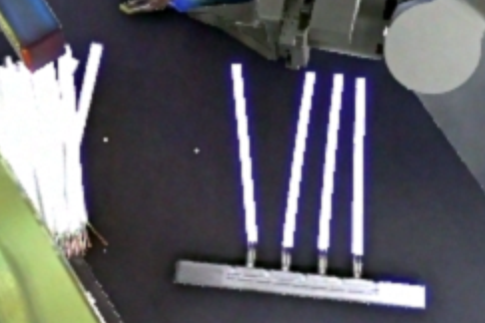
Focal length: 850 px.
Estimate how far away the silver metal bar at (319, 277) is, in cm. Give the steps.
Real size ≈ 19.2 cm
Endpoints: (174, 262), (425, 289)
Size in the image = √((425 - 174)² + (289 - 262)²) = 252 px
Distance = focal length · real size / size in the image = 850 · 19.2 / 252 = 64.8 cm
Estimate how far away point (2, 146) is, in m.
0.633
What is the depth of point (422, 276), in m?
0.659
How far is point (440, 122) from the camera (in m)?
1.686
